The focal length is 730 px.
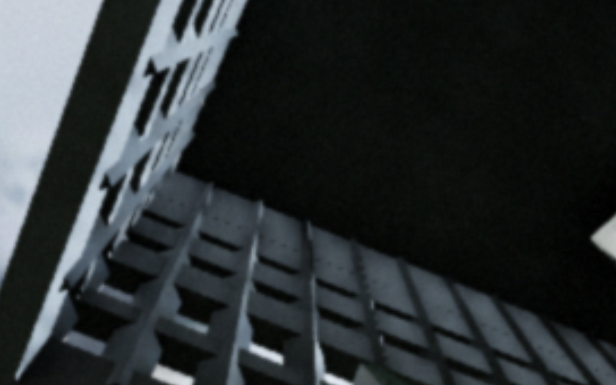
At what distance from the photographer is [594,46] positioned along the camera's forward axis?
432 mm

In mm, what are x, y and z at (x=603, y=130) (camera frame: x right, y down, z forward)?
(163, -33, 443)

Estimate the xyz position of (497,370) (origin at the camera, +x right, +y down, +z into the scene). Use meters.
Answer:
(0.085, 0.082, 0.343)

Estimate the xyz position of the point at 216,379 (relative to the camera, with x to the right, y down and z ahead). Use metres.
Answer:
(-0.030, 0.060, 0.229)

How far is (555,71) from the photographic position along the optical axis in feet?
1.425

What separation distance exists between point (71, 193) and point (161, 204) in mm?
203

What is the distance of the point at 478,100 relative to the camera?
0.437 m

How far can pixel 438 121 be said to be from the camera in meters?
0.440

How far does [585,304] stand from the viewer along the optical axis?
0.468m

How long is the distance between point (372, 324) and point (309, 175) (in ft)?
0.451

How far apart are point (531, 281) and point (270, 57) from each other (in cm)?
20.8

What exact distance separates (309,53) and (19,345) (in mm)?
286

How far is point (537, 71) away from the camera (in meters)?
0.434

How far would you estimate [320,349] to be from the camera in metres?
0.294

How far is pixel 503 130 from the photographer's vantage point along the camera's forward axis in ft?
1.449

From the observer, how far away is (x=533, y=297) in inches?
18.37
